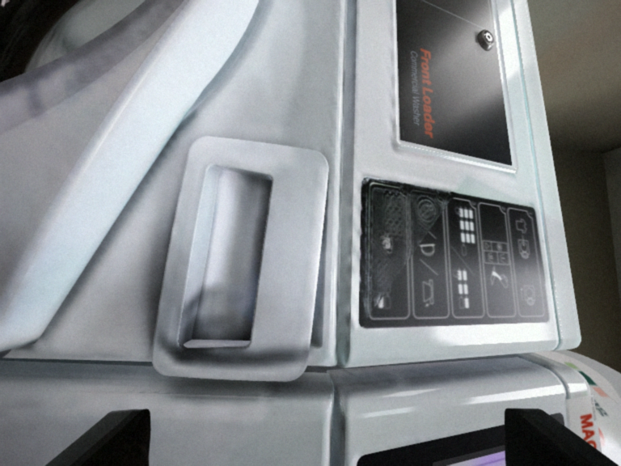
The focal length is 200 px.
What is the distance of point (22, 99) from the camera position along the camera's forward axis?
0.335 feet

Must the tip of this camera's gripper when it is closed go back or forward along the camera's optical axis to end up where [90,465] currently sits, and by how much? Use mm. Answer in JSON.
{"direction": "back", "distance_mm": 26}

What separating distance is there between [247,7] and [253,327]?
235 mm

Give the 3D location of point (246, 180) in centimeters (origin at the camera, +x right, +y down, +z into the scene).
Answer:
(-4.6, -3.8, 14.0)

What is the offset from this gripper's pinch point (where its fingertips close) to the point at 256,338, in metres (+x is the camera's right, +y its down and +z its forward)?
(-0.038, 0.015, 0.061)

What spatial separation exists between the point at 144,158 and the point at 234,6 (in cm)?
12.7

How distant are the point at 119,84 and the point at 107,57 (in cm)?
1.9

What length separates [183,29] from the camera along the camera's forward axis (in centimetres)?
11.7

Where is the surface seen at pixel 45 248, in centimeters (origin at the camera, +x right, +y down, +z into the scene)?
(-13.4, 0.8, 9.9)

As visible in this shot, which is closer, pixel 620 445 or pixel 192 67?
pixel 192 67

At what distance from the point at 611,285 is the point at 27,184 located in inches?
79.57

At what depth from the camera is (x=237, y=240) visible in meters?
0.14

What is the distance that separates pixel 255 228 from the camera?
0.451ft

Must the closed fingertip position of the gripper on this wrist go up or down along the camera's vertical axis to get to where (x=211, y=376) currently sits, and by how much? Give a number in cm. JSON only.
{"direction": "down", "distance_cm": 3.7}

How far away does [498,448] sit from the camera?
14.6 centimetres

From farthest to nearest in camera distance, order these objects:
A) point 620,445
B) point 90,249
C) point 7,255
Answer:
point 620,445 > point 90,249 > point 7,255

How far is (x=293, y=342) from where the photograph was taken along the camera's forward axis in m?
0.12

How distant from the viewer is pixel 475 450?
0.14m

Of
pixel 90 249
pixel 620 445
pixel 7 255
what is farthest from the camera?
pixel 620 445

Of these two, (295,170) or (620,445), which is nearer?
(295,170)

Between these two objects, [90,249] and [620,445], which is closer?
[90,249]

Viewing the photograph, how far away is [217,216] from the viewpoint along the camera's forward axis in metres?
0.14

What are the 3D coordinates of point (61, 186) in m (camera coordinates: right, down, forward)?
(-0.125, -0.023, 0.098)

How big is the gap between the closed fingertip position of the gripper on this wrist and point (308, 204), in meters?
0.10

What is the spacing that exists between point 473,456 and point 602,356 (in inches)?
66.79

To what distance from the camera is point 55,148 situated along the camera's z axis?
0.10 metres

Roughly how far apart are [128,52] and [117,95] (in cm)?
2.6
